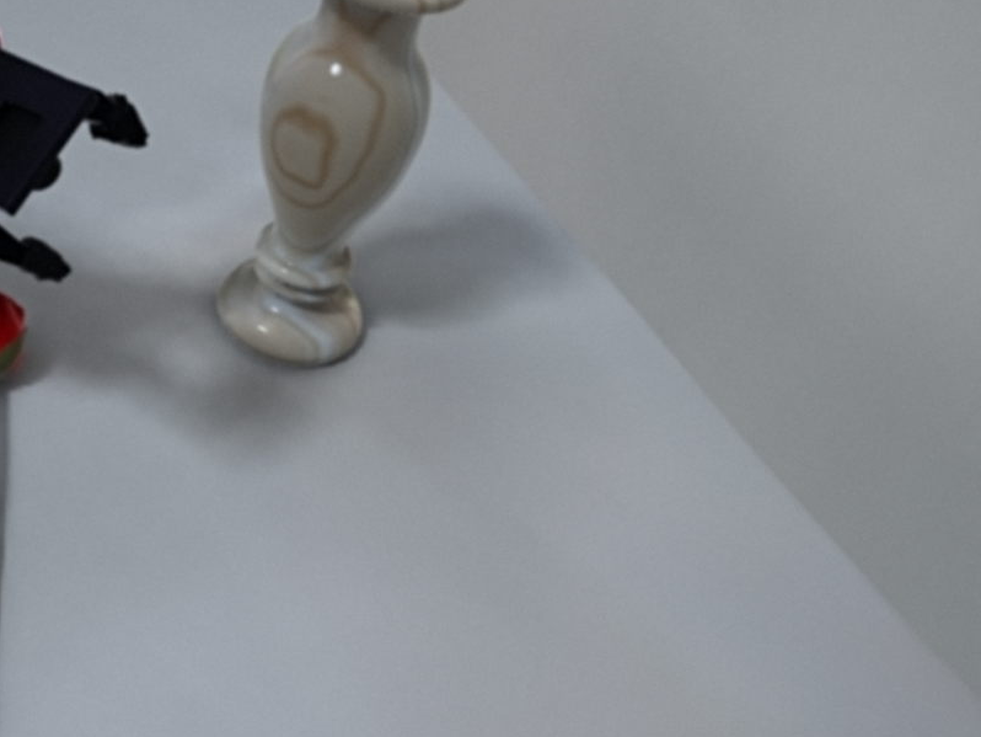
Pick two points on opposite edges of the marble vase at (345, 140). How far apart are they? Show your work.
Real size ≈ 7.0 cm
Edge pixels: (258, 112), (412, 163)
Size in the image = √((412 − 258)² + (163 − 112)²) = 162 px
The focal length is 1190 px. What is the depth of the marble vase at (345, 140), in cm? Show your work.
Distance from the camera = focal length × real size / size in the image = 1190 × 7.0 / 162 = 51.4 cm
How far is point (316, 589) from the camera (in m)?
0.500
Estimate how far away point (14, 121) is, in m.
0.370
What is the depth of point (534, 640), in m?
0.511
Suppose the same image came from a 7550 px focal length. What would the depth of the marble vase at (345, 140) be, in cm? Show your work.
Distance from the camera = focal length × real size / size in the image = 7550 × 7.0 / 162 = 326.2 cm
